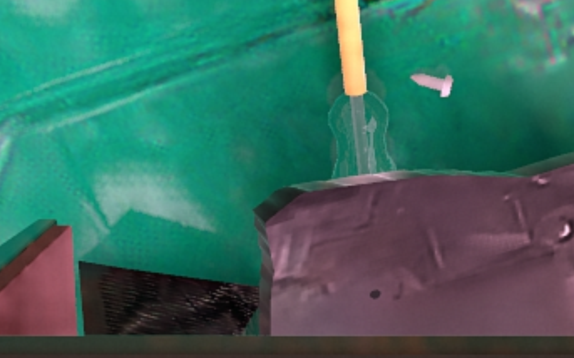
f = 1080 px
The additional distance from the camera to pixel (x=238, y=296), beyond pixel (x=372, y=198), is 6.2 cm.
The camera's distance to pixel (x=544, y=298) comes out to 32.8 cm.
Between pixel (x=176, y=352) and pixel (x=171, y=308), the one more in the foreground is pixel (x=176, y=352).
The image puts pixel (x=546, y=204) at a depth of 31.1 cm.
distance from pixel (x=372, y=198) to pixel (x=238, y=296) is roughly 8.1 cm
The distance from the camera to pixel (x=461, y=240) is 31.4 cm.
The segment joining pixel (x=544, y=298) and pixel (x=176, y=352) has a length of 24.0 cm.
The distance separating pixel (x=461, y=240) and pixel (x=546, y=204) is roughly 2.7 cm.
